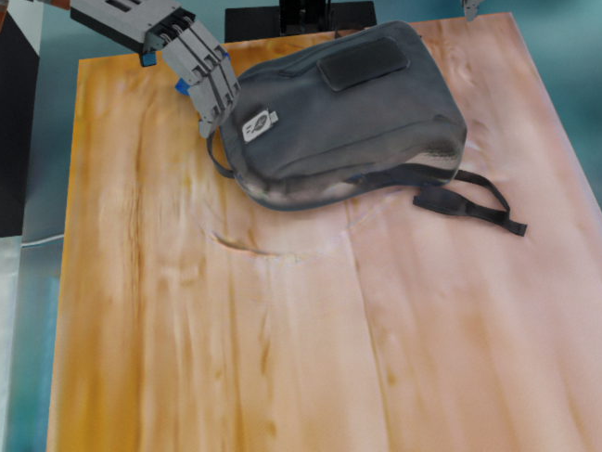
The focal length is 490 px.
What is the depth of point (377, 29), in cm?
95.5
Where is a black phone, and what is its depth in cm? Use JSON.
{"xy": [390, 58], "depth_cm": 89.5}
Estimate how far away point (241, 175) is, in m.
0.905
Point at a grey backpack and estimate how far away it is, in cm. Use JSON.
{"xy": [274, 161], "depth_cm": 88.9}
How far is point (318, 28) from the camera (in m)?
1.566
